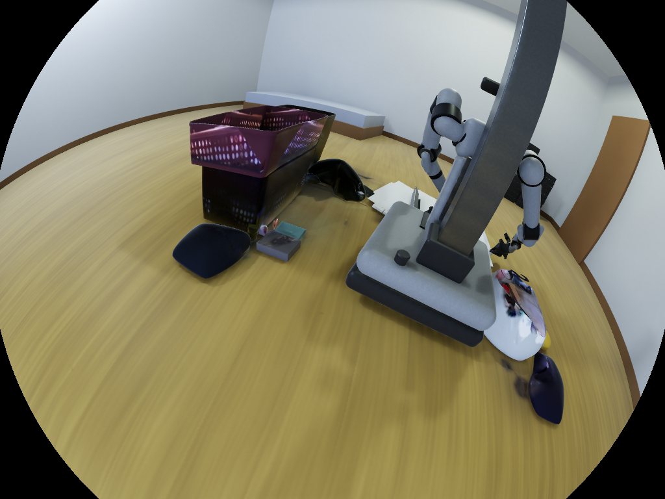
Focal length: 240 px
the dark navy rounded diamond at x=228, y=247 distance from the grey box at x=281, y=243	20 cm
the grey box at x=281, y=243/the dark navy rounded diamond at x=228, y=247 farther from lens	the grey box
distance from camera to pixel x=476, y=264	72 cm
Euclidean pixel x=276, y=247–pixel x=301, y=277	14 cm
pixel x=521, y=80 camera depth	30 cm
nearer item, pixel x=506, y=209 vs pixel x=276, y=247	pixel x=276, y=247
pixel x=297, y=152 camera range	88 cm
